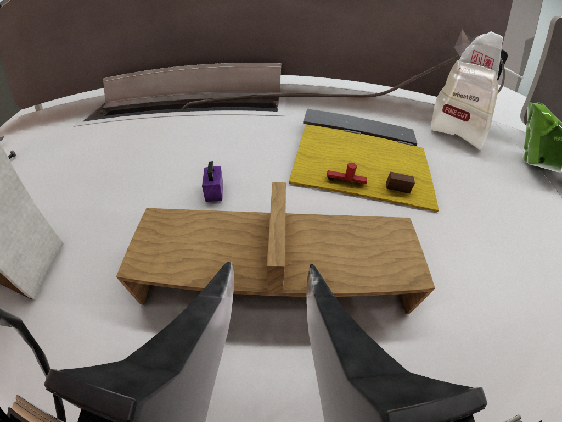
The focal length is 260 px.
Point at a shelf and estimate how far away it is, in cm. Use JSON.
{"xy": [200, 253], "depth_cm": 14.7}
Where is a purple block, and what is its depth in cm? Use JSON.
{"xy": [216, 178], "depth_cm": 22.4}
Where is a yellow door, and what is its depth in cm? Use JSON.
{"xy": [391, 168], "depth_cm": 26.5}
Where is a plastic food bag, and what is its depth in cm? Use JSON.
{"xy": [468, 93], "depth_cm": 29.1}
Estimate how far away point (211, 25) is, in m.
0.379
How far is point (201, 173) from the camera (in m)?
0.261
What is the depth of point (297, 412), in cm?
11.7
